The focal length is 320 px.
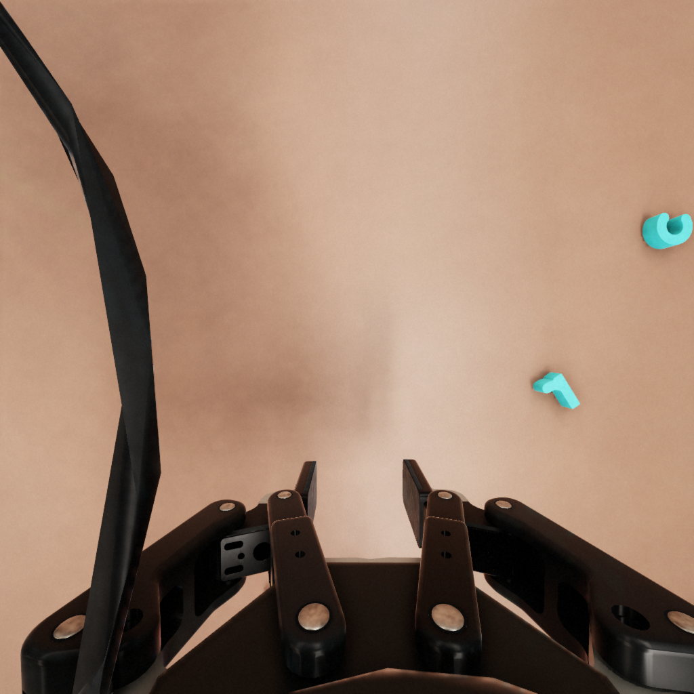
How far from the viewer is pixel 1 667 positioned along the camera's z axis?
0.22m

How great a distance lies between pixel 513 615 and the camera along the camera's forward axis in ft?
0.23

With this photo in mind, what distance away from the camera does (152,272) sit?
0.714ft

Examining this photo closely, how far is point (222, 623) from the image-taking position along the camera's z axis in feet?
0.73

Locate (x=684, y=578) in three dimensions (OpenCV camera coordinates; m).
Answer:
(0.246, 0.168, 0.234)

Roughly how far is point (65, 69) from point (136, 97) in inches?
1.93

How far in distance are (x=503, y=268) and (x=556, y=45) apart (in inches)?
6.32

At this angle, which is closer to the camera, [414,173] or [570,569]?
[570,569]

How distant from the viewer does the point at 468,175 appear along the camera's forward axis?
225 millimetres

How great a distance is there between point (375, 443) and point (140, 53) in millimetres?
308

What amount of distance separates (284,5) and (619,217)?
275 mm

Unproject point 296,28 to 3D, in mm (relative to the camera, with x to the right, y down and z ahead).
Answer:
(-34, -217, 220)

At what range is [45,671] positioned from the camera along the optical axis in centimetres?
5.8

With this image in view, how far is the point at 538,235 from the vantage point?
0.746ft

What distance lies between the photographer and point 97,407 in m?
0.22

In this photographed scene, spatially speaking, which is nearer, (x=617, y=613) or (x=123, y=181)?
(x=617, y=613)
